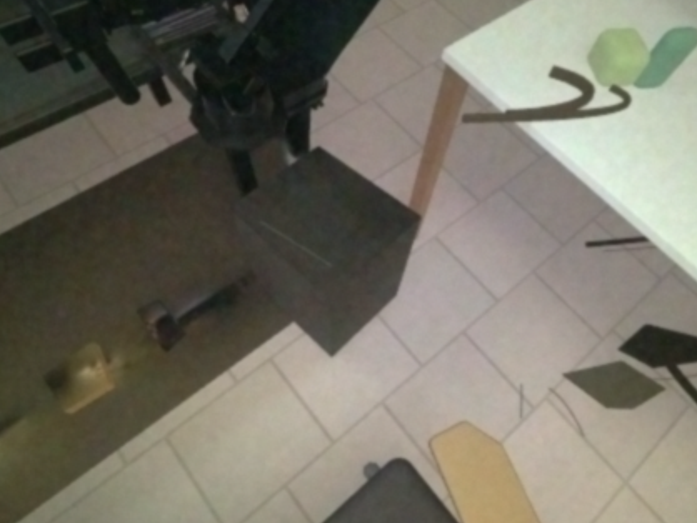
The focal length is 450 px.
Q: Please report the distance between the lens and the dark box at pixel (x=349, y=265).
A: About 96.1 cm
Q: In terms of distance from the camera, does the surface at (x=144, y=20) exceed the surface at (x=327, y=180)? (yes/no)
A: No
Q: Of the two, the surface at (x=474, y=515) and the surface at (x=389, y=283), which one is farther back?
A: The surface at (x=389, y=283)
